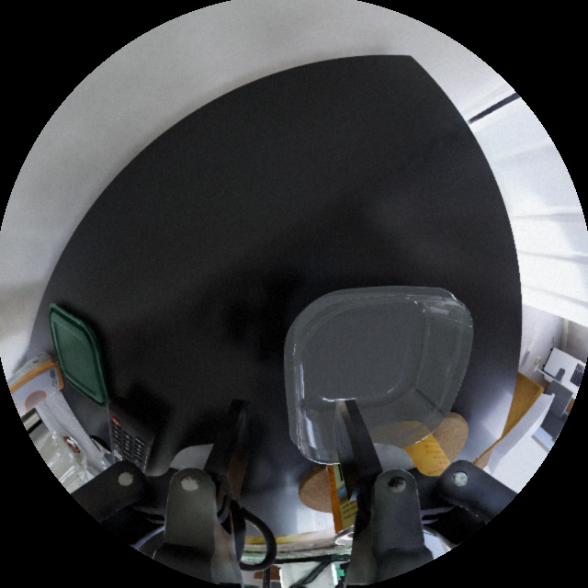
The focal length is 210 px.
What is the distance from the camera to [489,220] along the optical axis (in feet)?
0.301

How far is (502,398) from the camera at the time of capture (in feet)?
0.420

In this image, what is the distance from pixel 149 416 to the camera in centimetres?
11.5

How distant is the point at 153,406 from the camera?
4.49 inches

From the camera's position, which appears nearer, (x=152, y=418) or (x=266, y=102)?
(x=266, y=102)

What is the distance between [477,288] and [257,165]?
15.3 centimetres

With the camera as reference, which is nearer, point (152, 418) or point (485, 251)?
point (485, 251)

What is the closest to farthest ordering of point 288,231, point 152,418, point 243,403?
point 243,403 < point 288,231 < point 152,418

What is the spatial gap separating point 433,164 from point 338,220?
7.4 cm

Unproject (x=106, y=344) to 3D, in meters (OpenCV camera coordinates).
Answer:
(-0.137, 0.037, 0.104)

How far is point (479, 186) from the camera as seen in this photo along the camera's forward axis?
3.43 inches

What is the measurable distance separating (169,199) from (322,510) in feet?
1.017

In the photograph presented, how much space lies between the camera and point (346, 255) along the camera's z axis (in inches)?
3.78

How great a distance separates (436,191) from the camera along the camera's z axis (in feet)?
0.292

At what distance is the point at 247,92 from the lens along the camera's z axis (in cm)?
7.6

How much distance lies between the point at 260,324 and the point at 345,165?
9.1cm

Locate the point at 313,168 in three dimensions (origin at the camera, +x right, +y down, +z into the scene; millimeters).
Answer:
(10, -61, 87)
